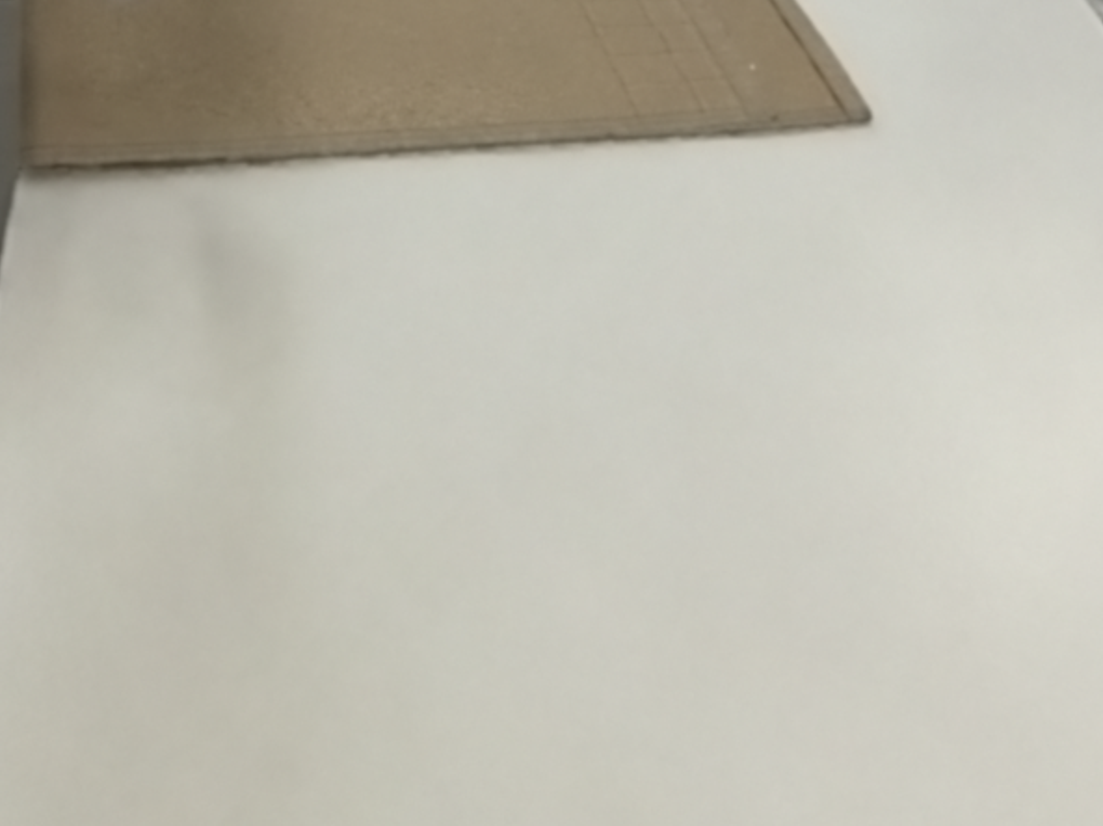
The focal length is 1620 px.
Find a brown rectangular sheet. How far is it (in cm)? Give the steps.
Location: (415, 10)
Edges: (19, 7), (801, 7)
Size in the image = 801 − 19 = 782 px
Actual size ≈ 41.9 cm
Distance = focal length × actual size ÷ size in the image = 1620 × 41.9 ÷ 782 = 86.8 cm
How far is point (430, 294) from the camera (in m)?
0.692
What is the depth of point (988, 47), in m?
0.937
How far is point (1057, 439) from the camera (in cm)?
67.2
